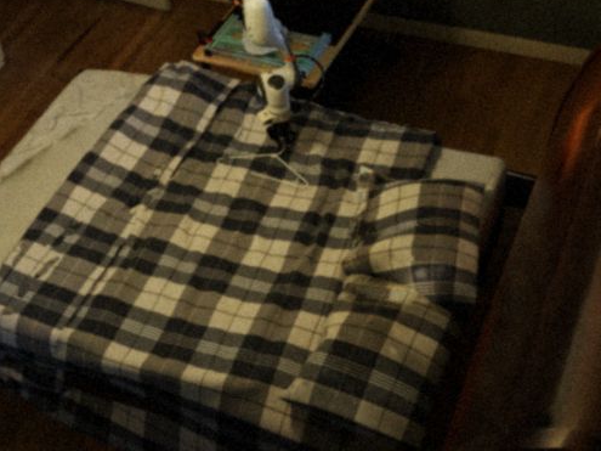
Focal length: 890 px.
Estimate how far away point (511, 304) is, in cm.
250.6
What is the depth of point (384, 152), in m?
3.573
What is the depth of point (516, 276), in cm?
260.8
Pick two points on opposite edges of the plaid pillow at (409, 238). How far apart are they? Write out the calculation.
Physical size ≈ 48.4 cm
Edges: (349, 231), (478, 248)
Apparent size = sqrt((478 - 349)^2 + (248 - 231)^2) = 130 px
